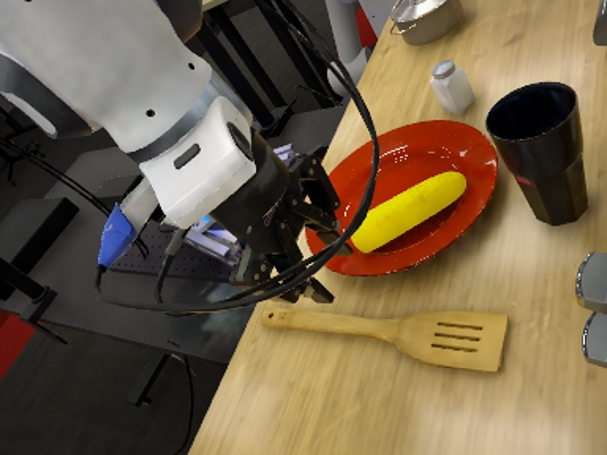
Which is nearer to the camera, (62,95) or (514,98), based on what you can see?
(62,95)

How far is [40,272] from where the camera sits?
134.7cm

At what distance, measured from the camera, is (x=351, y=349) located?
554mm

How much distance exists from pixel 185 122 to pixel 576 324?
363mm

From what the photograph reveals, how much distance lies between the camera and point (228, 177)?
321 millimetres

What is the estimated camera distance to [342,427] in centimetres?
50.0

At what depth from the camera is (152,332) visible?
0.927m

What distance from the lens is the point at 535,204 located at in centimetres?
50.6

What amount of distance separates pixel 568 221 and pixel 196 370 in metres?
1.637

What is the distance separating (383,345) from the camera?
536 mm

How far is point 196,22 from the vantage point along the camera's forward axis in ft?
1.441

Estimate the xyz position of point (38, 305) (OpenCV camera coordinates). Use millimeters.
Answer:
(-594, 176, 1181)

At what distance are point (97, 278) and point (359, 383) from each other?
27.3cm

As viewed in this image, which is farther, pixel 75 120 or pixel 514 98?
pixel 514 98

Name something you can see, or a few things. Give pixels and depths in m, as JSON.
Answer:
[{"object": "wooden slotted spatula", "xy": [421, 329], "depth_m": 0.513}, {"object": "silver pot", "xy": [414, 37], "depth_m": 0.881}, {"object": "salt shaker", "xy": [449, 84], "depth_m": 0.687}, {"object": "yellow corn", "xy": [438, 195], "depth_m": 0.586}, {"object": "black cup", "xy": [531, 125], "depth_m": 0.499}]

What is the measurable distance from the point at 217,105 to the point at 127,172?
4.020ft

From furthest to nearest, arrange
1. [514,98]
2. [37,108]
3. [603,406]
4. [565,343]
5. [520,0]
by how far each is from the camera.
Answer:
[520,0], [514,98], [565,343], [603,406], [37,108]

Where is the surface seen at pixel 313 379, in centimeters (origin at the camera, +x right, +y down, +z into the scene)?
(1.1, 16.4, 55.5)
